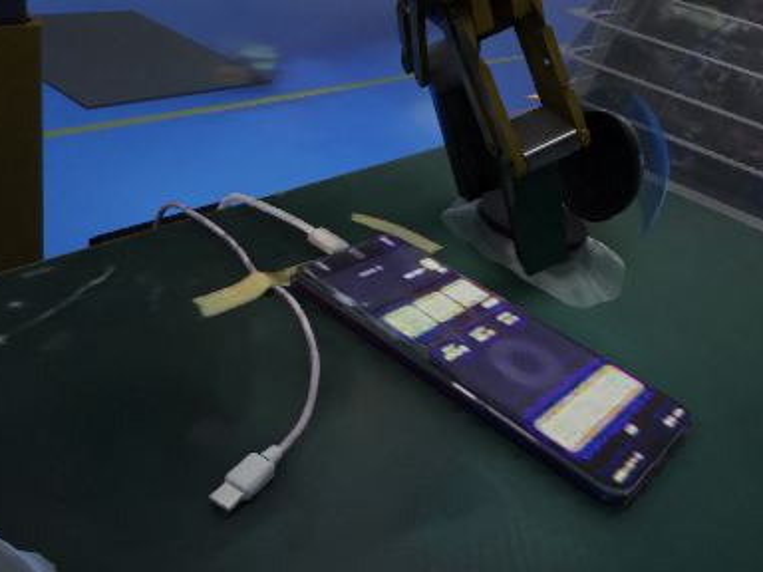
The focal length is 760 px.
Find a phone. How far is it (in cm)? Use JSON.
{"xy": [414, 318], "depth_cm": 30.6}
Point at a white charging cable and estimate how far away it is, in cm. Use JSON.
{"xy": [312, 346], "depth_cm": 28.5}
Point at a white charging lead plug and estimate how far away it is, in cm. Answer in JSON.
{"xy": [227, 499], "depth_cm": 21.5}
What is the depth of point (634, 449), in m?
0.263
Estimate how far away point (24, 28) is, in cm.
60.3
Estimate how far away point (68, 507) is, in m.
0.208
